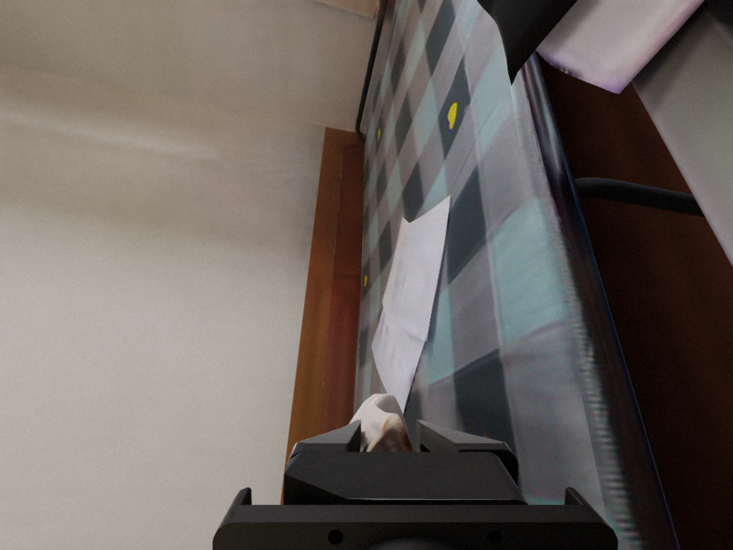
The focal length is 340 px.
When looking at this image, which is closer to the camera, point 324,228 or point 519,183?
point 519,183

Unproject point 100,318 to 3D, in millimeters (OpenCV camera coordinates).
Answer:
(-818, 133, 1039)

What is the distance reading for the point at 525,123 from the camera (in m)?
0.329

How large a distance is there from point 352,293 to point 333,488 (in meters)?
1.093

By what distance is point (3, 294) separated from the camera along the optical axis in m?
1.012

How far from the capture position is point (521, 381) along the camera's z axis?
0.864ft

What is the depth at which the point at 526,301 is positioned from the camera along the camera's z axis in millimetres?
268

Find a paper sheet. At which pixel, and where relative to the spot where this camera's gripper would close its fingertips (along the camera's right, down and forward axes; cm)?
(406,291), offset (5.9, -5.7, 41.0)

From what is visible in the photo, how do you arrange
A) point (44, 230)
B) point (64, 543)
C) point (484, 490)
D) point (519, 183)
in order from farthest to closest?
point (44, 230), point (64, 543), point (519, 183), point (484, 490)

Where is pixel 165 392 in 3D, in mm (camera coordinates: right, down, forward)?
(-590, 344, 991)

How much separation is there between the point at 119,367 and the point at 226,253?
46.8cm

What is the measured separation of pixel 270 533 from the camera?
8.5 centimetres

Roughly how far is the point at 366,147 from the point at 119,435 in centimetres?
123.2

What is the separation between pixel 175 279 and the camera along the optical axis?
1135mm

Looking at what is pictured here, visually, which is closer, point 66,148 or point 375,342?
point 375,342

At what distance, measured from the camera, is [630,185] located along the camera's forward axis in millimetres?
350

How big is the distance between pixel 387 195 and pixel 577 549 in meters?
0.850

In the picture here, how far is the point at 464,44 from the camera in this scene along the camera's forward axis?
49.4 cm
